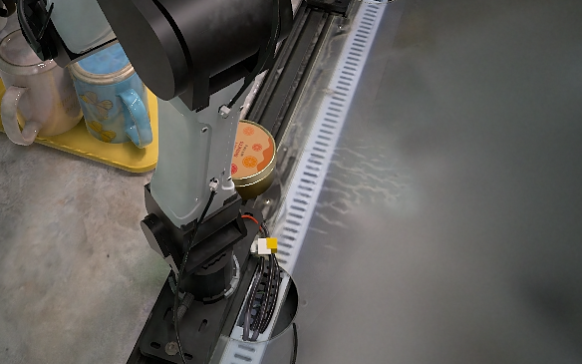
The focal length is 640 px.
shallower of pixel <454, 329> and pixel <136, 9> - pixel <136, 9>
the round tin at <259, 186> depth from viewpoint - 30.3 inches
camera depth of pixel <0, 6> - 36.0 inches
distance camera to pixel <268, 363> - 25.9 inches
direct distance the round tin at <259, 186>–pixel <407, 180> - 7.5 inches
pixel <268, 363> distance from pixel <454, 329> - 8.1 inches
